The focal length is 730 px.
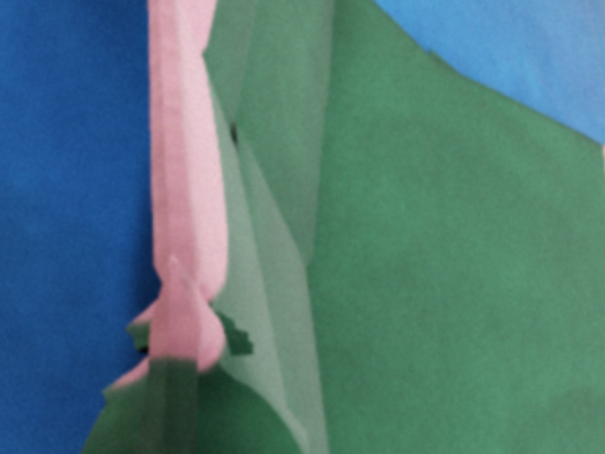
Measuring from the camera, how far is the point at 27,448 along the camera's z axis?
167 millimetres

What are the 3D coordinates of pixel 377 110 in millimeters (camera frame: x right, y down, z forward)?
(31, -47, 296)

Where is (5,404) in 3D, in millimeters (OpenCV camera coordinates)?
(-66, 40, 166)

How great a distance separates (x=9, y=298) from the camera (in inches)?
6.80

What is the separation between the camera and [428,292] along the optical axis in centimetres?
29.3

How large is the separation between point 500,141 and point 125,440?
1.117ft

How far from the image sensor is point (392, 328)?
0.873 feet

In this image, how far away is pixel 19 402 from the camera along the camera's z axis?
16.8 centimetres

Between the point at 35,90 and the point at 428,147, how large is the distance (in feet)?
0.595

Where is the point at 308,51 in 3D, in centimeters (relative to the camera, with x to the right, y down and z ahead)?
(0.2, -5.9, 24.6)

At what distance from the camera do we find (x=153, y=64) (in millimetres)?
104

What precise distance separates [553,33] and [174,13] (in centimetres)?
43.9

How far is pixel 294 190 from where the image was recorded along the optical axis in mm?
223

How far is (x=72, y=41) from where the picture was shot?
0.204 meters

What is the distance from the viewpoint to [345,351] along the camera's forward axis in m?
0.241

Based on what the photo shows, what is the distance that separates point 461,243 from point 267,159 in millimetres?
151
